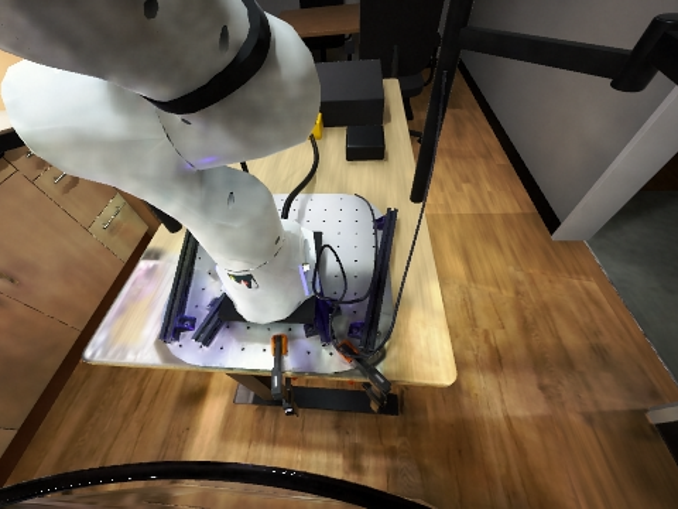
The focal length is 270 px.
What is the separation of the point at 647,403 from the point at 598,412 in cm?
20.0

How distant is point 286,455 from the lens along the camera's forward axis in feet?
3.429

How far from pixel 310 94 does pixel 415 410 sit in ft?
4.054

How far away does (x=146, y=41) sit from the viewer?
0.131 metres

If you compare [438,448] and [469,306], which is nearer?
[438,448]

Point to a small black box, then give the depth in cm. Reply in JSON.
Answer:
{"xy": [372, 147], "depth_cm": 78.0}

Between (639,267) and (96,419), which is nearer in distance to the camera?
(96,419)

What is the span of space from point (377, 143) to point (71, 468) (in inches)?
66.74

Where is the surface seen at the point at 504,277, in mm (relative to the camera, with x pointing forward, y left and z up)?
(1490, -883, -125)

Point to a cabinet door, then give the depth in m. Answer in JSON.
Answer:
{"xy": [62, 276], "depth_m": 1.184}

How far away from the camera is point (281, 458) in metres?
1.040

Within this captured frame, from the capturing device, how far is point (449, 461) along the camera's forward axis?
3.352 ft

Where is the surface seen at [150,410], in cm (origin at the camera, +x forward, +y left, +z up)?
(115.6, 83.8, -69.0)

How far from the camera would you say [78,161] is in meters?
0.212

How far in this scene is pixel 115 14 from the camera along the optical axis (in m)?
0.116

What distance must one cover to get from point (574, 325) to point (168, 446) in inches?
73.51

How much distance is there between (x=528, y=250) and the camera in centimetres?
159.0

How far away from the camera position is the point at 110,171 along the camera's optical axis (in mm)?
221

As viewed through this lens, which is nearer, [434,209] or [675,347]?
[675,347]
